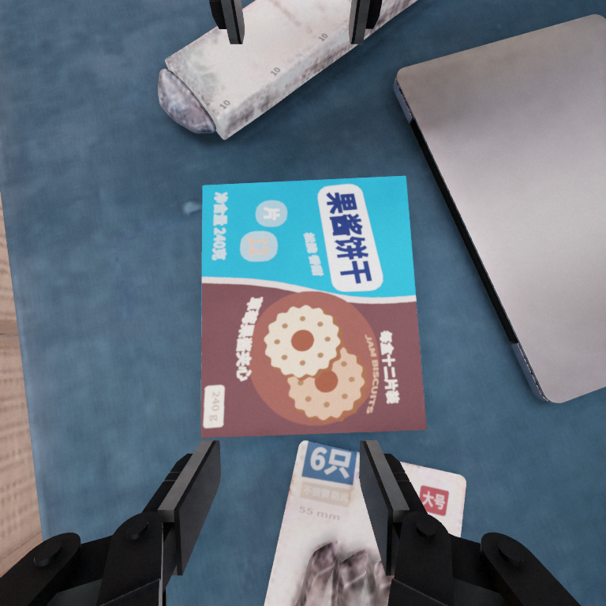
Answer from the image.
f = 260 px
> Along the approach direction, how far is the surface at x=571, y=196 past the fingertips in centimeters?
approx. 11.4 cm
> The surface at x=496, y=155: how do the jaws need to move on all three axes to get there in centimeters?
16.9 cm right, 18.3 cm up, 12.4 cm forward
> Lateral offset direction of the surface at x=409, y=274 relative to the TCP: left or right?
right
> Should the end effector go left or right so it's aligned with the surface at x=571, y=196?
right
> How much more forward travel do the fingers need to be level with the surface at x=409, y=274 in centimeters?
approx. 6.2 cm
